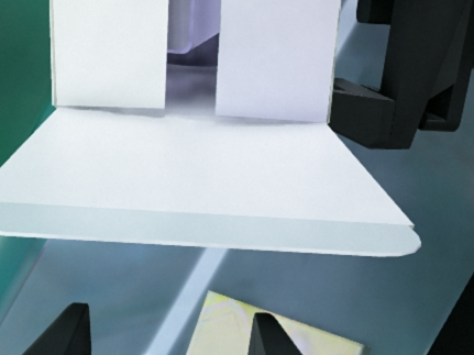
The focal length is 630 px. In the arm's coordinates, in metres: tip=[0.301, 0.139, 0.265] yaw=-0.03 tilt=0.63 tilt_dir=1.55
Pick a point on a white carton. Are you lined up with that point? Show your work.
White carton: at (261, 136)
Spot straight below the gripper: (180, 255)
Gap right in the image ≈ 0.019 m
Gap up in the image ≈ 0.041 m
Image right, in the arm's axes = (cos(yaw), sin(yaw)) = (cos(-0.03), sin(-0.03)) = (1.000, -0.030)
Image up, in the arm's axes = (-sin(yaw), cos(yaw)) = (0.030, 1.000)
Move = gap right × image right + gap up × image up = 0.019 × (1.000, -0.030) + 0.041 × (0.030, 1.000) = (0.020, 0.040) m
Goal = tip + move = (0.301, 0.139) + (0.020, 0.040) = (0.321, 0.179) m
Length of the move = √(0.020² + 0.040²) = 0.045 m
Lined up (within 0.02 m)? 0.045 ≥ 0.02, so no
